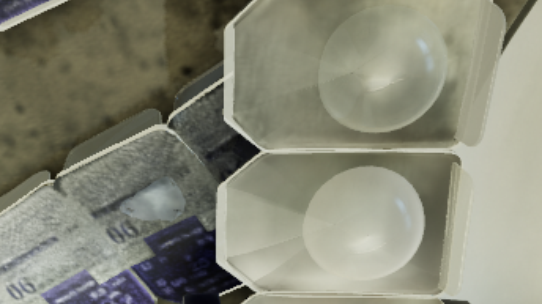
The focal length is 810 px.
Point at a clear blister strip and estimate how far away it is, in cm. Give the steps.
Location: (404, 84)
Opposite edges: (228, 175), (473, 194)
Apparent size = √((473 − 228)² + (194 − 175)²) = 246 px
Real size ≈ 4.4 cm
Distance from the camera = focal length × real size ÷ apparent size = 810 × 4.4 ÷ 246 = 14.5 cm
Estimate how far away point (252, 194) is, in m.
0.152
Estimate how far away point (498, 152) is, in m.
0.254
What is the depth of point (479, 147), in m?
0.244
